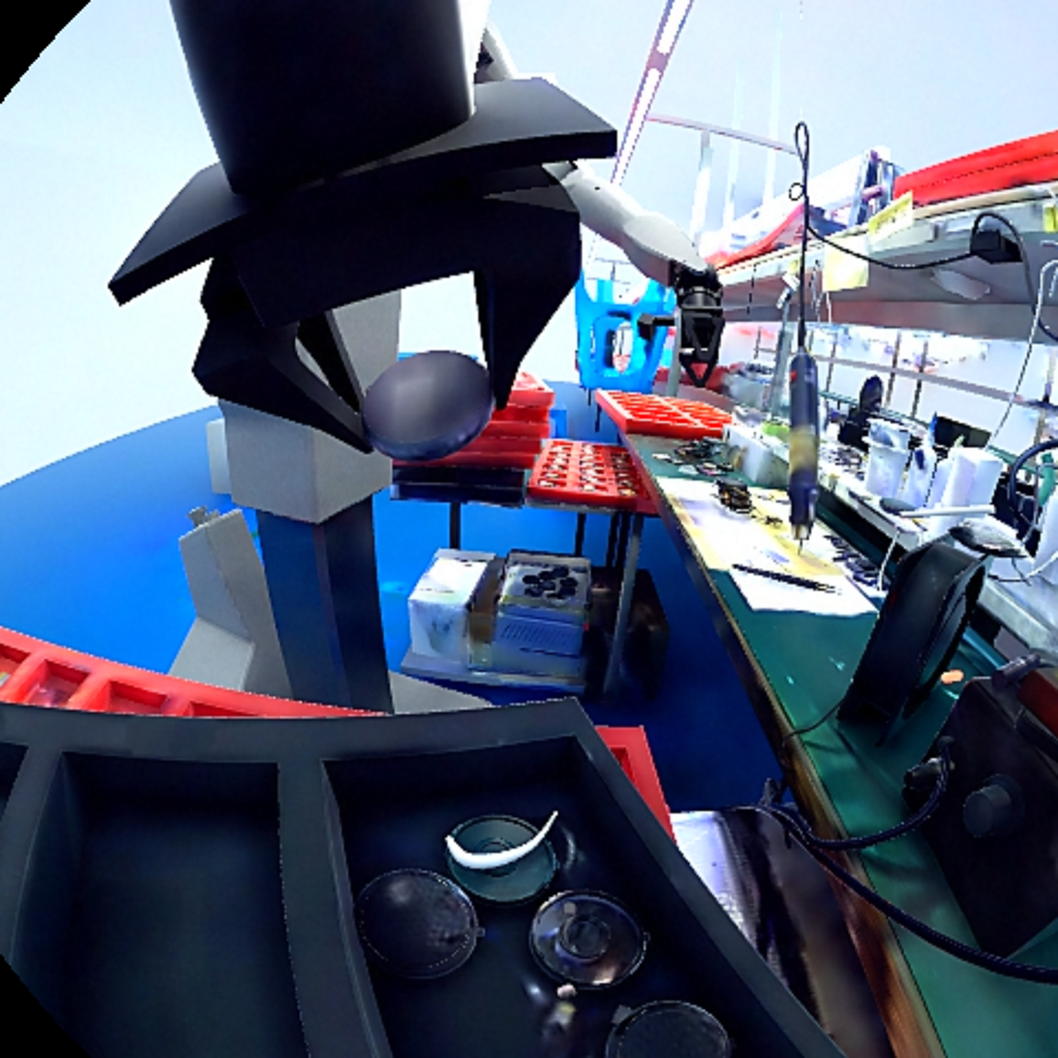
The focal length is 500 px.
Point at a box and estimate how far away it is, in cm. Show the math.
Position in the image: (514, 571)
Opposite edges: (500, 577), (590, 585)
Span in the image = √((590 - 500)² + (585 - 577)²) = 90 px
Physical span ≈ 24.5 cm
Distance from the camera = focal length × physical span / span in the image = 500 × 24.5 / 90 = 136.1 cm
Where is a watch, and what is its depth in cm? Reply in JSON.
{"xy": [428, 424], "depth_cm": 14.6}
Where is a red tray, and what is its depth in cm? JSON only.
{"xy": [688, 428], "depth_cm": 110.5}
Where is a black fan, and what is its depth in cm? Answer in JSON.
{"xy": [951, 596], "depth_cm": 21.2}
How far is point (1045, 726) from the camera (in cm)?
13.6
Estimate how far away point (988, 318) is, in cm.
72.5
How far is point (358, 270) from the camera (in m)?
0.082
